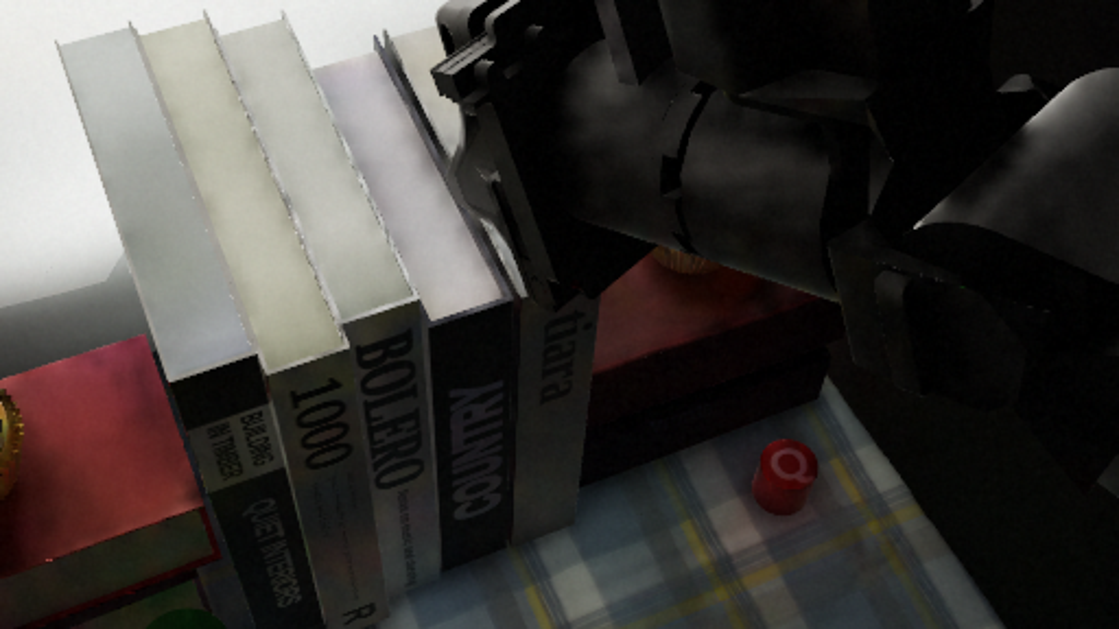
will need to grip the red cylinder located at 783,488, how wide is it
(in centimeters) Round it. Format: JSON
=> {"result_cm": 3}
